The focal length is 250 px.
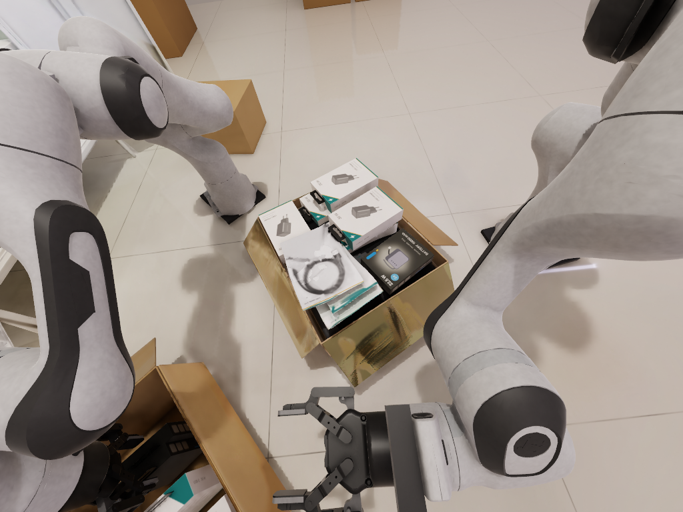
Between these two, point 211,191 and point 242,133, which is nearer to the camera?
point 211,191

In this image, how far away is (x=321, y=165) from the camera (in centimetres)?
102.2

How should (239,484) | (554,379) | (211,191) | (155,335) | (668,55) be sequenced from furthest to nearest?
1. (211,191)
2. (155,335)
3. (554,379)
4. (239,484)
5. (668,55)

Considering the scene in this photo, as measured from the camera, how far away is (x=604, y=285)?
0.68 meters

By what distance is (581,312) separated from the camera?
0.65m

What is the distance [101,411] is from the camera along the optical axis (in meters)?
0.25

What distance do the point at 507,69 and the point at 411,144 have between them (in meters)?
0.77

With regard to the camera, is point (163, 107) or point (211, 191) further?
point (211, 191)

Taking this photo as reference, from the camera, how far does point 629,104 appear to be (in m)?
0.17

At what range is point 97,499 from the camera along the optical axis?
34.5 cm

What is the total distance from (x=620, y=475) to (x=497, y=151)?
97.7cm

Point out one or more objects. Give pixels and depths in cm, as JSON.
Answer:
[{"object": "white cable packs", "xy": [333, 293], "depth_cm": 47.6}, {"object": "black power bank box", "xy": [399, 267], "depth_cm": 54.0}, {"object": "white charger box", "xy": [383, 215], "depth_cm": 57.7}]

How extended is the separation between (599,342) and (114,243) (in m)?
1.51

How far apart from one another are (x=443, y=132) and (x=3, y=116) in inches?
46.70

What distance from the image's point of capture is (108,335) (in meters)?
0.28

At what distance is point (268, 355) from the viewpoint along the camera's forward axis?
0.66 meters

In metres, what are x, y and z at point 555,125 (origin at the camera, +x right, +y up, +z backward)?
(0.404, 0.248, -0.472)

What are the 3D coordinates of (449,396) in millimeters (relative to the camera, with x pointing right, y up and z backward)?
(251, -327, -581)
